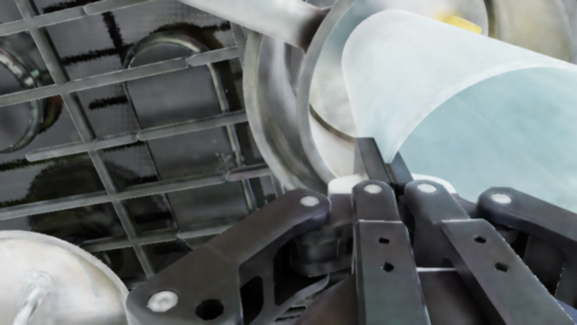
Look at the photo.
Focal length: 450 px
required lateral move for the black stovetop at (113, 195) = left
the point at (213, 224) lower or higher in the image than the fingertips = lower
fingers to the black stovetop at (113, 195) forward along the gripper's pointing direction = 188 mm
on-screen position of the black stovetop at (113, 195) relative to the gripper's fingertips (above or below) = below
